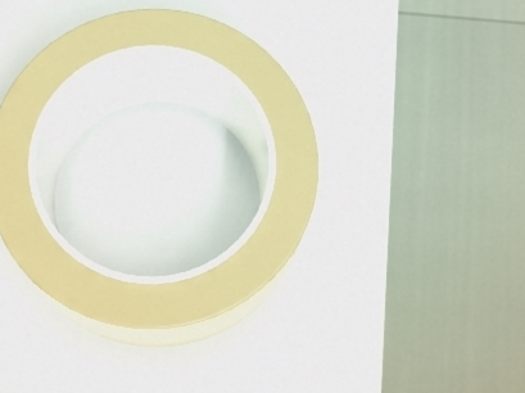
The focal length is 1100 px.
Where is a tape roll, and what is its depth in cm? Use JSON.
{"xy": [66, 71], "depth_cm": 35.2}
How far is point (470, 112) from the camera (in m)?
1.170
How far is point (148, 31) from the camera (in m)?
0.356
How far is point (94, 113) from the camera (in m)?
0.389
